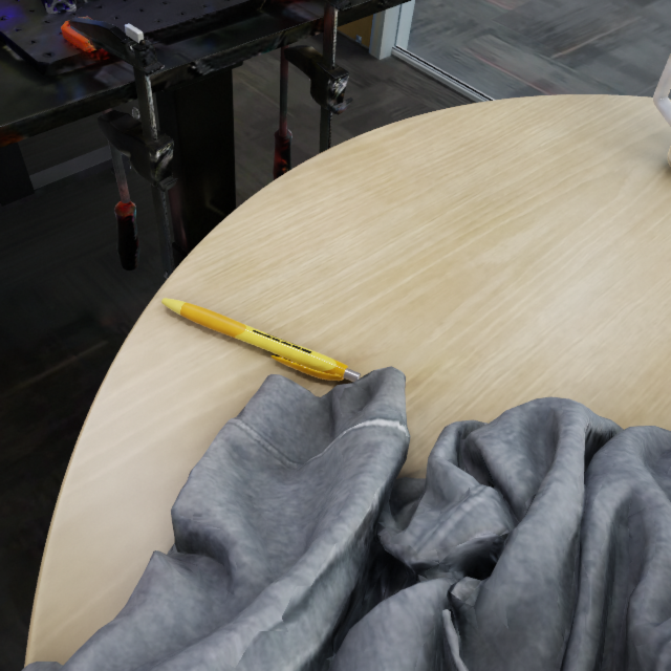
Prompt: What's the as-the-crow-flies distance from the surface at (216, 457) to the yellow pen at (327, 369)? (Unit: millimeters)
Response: 90 mm.

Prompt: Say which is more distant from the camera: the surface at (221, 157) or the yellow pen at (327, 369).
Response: The surface at (221, 157).

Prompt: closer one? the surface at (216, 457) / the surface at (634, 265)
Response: The surface at (216, 457).

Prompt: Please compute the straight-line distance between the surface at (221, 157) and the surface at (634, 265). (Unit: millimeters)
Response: 459 mm.

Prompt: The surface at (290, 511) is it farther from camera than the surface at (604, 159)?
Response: No.

